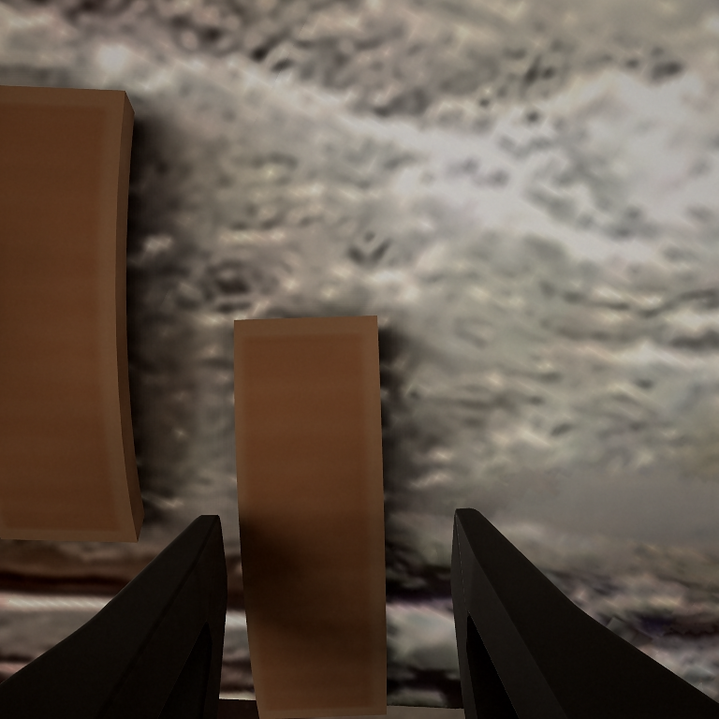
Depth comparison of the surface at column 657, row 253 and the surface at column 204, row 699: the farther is the surface at column 657, row 253.
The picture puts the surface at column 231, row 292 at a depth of 123 millimeters.
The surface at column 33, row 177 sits 108 millimeters from the camera.
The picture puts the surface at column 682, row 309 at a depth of 125 millimeters.
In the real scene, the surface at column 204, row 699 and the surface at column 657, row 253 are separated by 90 millimeters, point to point.
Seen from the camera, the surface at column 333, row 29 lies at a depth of 115 millimeters.
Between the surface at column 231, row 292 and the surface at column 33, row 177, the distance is 32 millimeters.
